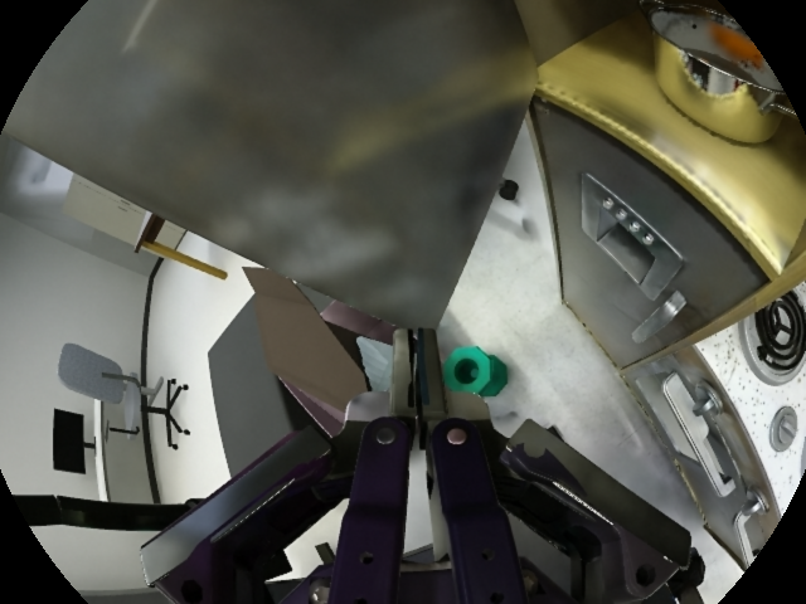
side shift to align with the pot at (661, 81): right by 0.192 m
the spot at (642, 296) horizontal side vs hand: right
TCP to the spot at (393, 66) along tool axis: 0.042 m
